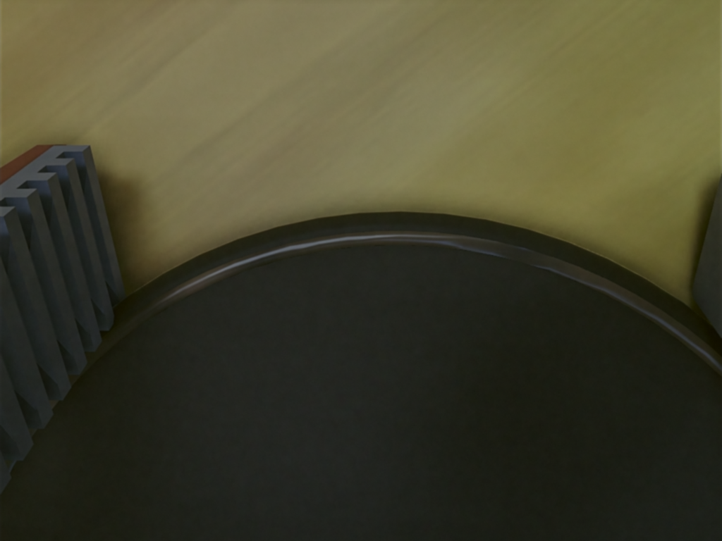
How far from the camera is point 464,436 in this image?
7.5cm

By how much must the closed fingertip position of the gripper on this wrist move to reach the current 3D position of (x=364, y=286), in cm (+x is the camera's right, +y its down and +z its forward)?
(-0.4, 0.7, 0.0)

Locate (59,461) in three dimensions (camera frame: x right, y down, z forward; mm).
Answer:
(-35, 22, 78)

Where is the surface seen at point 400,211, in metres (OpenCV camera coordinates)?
(0.004, -0.007, 0.077)

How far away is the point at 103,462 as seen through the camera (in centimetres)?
7.7

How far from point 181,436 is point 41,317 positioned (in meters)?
0.023

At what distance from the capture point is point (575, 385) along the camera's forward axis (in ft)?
0.244

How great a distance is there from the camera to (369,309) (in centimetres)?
7.5

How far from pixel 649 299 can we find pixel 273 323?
0.138 ft

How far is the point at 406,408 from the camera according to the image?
7.5 centimetres

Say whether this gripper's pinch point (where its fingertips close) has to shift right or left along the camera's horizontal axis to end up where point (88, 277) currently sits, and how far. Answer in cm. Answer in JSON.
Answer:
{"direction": "left", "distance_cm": 3.4}

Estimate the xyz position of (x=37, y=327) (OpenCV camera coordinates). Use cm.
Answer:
(-3.0, 0.5, 6.1)

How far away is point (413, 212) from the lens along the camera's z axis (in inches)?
3.02

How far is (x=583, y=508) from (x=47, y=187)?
0.215 feet

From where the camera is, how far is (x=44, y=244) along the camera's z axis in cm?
6.2

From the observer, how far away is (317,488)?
0.076m

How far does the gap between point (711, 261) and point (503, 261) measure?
0.022m

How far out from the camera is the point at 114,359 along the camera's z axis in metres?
0.077

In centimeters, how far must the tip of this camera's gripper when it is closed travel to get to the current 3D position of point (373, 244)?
0.4

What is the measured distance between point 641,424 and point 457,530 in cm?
2.4
